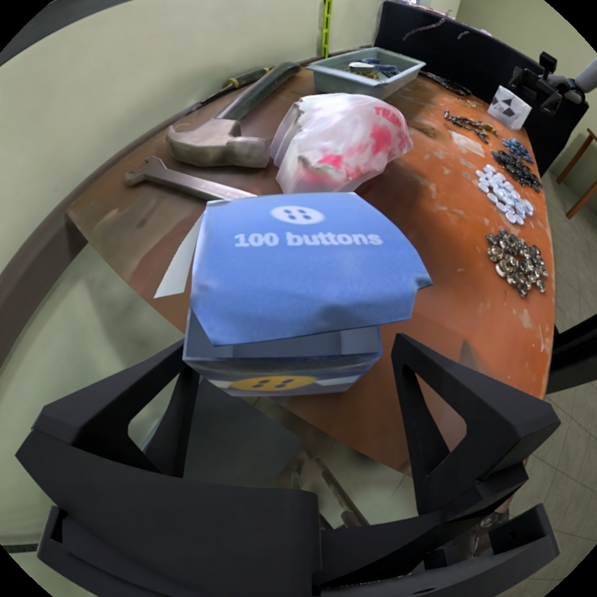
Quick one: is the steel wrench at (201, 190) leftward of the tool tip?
yep
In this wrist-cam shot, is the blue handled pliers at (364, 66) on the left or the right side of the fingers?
Right, as far as I can tell.
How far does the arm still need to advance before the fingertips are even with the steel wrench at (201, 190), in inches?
Roughly 5.0 in ahead of the tips.
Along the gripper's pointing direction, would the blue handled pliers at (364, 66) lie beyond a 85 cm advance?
nope
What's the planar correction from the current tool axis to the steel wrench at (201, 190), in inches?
You'd move 3.1 in left and 2.0 in up.
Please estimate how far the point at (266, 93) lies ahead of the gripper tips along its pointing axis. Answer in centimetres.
The point at (266, 93) is 29.6 cm ahead.
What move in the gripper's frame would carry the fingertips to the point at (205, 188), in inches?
Using the gripper's own axes, the move from the fingertips to the point at (205, 188) is 3.0 in left, 2.1 in up and 5.1 in forward.
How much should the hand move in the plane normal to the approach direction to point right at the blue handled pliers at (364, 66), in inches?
It's 4.2 in right and 9.2 in up in the gripper's frame.
